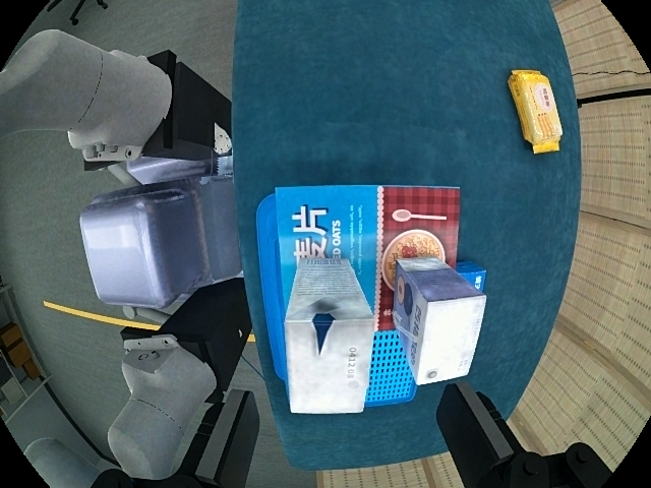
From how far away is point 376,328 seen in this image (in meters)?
0.231

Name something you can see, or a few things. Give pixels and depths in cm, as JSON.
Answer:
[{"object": "yellow snack packet", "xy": [534, 86], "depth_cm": 26.7}]

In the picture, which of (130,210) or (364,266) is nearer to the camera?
(364,266)

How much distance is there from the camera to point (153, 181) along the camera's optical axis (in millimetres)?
672

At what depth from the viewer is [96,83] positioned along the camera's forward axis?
15.2cm

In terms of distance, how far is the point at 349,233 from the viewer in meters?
0.209

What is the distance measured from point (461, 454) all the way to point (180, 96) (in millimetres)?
491

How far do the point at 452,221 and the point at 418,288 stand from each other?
0.306ft

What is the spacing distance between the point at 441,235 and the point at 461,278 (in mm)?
62

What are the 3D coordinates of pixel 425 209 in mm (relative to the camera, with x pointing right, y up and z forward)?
(87, 29, 206)

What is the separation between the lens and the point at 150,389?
0.290 metres

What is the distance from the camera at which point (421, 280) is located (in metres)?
0.163

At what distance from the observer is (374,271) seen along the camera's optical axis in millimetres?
217

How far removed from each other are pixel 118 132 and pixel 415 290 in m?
0.387

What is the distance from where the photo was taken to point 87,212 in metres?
0.321

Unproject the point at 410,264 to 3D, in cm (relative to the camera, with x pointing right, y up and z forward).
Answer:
(6.9, -1.7, 19.6)

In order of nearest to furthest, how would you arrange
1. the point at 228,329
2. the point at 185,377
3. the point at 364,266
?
the point at 364,266
the point at 185,377
the point at 228,329

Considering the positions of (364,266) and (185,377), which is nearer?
(364,266)
